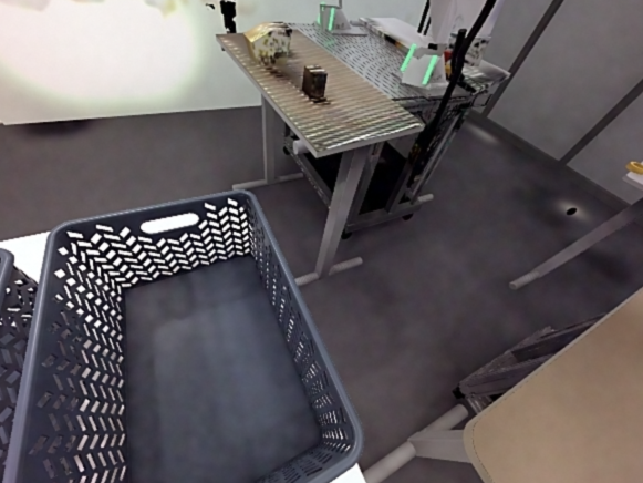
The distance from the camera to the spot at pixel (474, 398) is 98.2 centimeters.
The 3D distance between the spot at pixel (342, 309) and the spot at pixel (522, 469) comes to 104.1 centimeters.
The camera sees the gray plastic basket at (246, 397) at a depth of 27.8 centimeters.
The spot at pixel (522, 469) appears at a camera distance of 27.7 centimeters.
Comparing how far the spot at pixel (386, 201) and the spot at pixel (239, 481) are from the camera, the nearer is the spot at pixel (239, 481).
